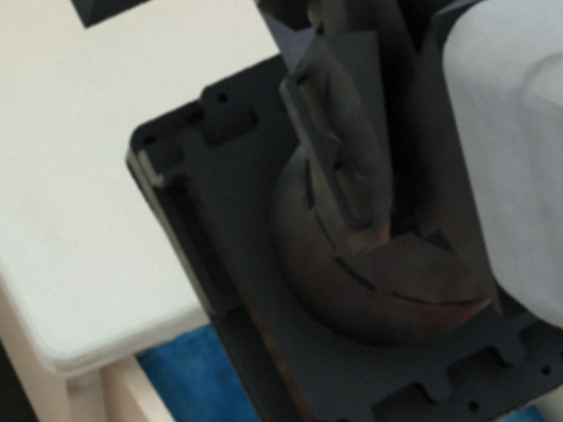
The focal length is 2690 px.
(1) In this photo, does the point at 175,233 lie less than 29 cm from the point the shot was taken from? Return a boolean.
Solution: false
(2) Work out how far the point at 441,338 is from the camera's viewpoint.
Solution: 63.2 cm
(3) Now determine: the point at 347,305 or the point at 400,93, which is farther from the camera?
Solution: the point at 347,305
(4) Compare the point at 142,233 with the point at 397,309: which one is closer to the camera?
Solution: the point at 397,309
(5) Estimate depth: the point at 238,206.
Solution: 63.1 cm
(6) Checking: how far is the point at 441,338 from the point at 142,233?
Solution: 12.0 cm
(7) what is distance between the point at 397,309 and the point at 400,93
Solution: 12.4 cm
